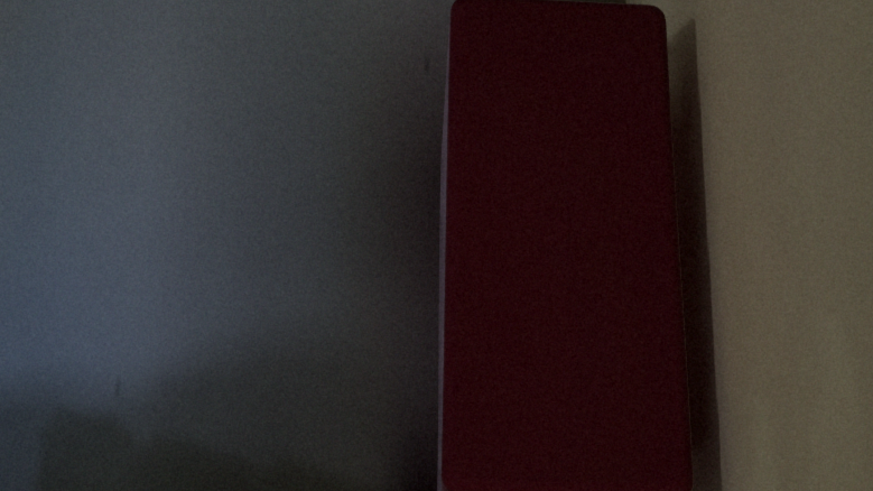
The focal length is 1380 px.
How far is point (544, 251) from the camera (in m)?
0.563
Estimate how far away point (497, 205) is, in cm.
57.0
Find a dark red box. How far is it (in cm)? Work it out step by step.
Pixel: (604, 411)
Endpoints: (439, 282), (681, 284)
Apparent span = sqrt((681 - 439)^2 + (284 - 282)^2) = 242 px
True span ≈ 9.8 cm
Depth = focal length * true span / apparent span = 1380 * 9.8 / 242 = 55.9 cm
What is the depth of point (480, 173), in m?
0.575
